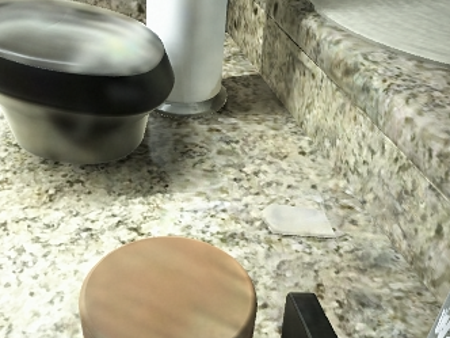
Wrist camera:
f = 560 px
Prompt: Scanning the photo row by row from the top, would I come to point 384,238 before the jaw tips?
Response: yes

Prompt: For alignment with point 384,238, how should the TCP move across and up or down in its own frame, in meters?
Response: right by 0.215m and down by 0.124m

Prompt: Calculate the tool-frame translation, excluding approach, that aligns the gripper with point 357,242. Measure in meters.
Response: right by 0.190m and down by 0.126m

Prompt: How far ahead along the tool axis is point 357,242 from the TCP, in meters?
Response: 0.320m

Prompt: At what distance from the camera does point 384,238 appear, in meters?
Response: 0.504m

